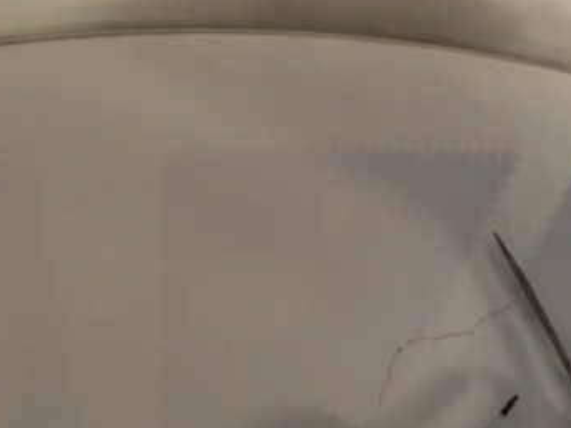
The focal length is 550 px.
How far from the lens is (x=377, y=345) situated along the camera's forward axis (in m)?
0.207

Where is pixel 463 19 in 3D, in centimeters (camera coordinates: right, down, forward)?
(17.4, -19.0, 50.0)

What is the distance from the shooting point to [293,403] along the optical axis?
180 millimetres

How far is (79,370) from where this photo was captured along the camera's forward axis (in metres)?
0.173

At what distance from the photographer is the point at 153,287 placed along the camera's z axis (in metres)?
0.208

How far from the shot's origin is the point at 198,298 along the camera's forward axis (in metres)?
0.208

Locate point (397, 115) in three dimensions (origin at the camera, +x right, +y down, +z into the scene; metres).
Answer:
(0.074, -0.066, 0.360)

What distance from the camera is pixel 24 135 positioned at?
0.905ft

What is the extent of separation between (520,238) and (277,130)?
0.480ft

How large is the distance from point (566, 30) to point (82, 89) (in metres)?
0.497

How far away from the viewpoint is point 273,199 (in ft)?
0.869

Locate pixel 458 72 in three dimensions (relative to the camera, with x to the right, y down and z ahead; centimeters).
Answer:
(14.9, -12.3, 45.4)

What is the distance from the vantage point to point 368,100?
0.370 meters

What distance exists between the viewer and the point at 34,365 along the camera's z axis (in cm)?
17.0
